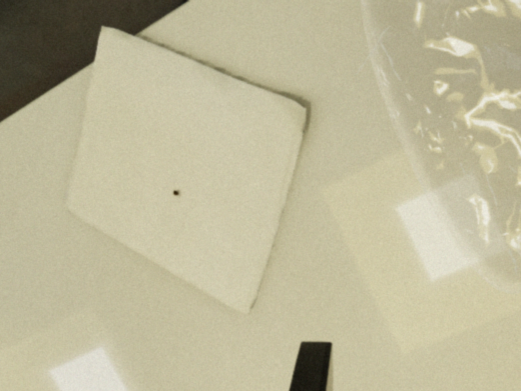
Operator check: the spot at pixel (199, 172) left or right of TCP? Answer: left
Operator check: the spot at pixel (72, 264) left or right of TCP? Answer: left
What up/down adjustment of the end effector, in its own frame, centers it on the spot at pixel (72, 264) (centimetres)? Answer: down 5.1 centimeters
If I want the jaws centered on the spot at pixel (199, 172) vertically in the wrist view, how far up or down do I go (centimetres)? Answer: up 0.6 centimeters
